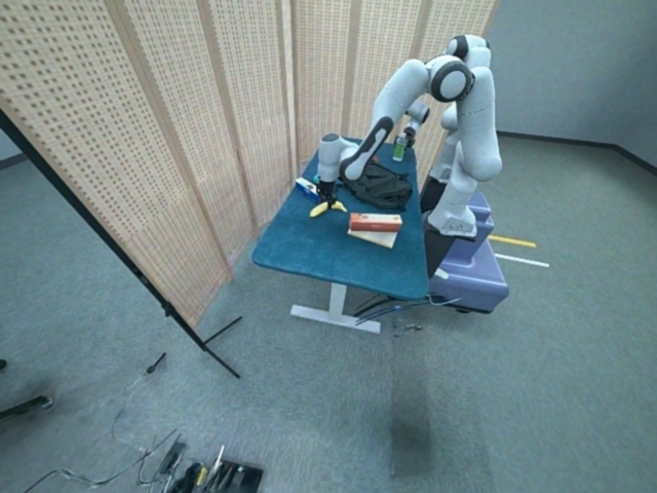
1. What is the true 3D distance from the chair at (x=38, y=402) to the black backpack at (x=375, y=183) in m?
approximately 1.957 m
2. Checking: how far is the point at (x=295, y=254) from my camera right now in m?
approximately 0.959 m
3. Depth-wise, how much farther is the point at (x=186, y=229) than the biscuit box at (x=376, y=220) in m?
approximately 0.157 m
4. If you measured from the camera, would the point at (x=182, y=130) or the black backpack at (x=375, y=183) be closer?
the point at (x=182, y=130)
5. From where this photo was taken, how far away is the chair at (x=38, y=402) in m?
approximately 1.075 m
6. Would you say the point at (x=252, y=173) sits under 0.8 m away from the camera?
no
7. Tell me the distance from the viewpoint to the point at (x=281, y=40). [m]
approximately 1.404 m
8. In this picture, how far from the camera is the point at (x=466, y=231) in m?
approximately 1.077 m
